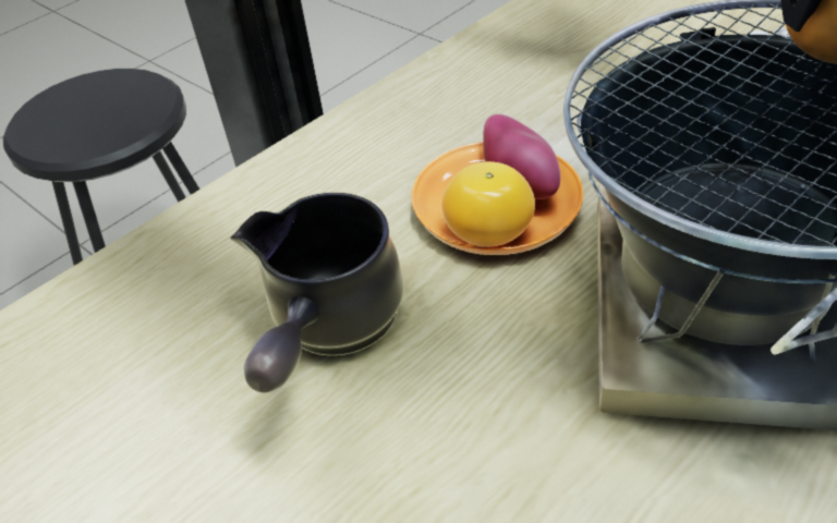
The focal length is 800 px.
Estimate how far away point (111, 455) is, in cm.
56.3
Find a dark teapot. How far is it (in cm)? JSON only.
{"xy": [352, 292], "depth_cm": 56.5}
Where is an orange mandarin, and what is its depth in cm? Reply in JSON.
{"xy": [499, 207], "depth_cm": 63.6}
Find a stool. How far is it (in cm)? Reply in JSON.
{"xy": [125, 111], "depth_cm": 142.1}
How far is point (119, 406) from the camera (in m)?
0.594
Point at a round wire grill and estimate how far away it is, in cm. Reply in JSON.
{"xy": [773, 250], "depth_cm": 41.0}
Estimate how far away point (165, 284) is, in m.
0.684
